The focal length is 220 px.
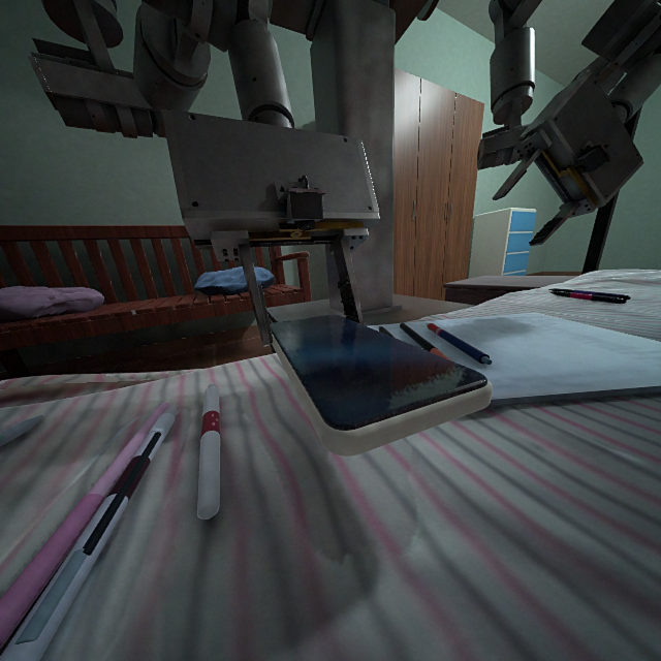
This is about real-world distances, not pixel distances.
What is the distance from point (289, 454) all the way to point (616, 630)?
131 mm

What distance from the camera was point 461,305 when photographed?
2.066ft

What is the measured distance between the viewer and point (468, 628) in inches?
2.60

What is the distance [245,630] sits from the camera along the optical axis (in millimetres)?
71

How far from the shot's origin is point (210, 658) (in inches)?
2.62

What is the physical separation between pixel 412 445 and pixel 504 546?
0.06 metres

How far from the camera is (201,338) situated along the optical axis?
1.77 metres

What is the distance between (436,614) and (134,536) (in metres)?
0.12

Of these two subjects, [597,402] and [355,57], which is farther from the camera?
[355,57]

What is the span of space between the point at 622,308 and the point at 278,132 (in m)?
0.57

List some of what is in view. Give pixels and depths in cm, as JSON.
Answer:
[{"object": "navy pen", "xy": [467, 350], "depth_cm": 22.8}, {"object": "black phone", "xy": [397, 385], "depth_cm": 9.3}, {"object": "pale pen", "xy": [14, 430], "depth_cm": 16.9}, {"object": "white pen", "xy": [75, 574], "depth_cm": 8.2}]

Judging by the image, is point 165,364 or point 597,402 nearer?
point 597,402

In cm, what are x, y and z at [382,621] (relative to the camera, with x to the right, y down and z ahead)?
(1.7, 9.2, 7.0)

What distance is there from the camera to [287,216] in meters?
0.17

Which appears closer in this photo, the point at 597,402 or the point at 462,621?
the point at 462,621

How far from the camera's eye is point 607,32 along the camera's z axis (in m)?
0.33

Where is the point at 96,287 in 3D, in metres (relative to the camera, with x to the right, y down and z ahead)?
(-1.516, -0.278, 1.429)

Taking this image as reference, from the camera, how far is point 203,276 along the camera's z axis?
4.723 feet
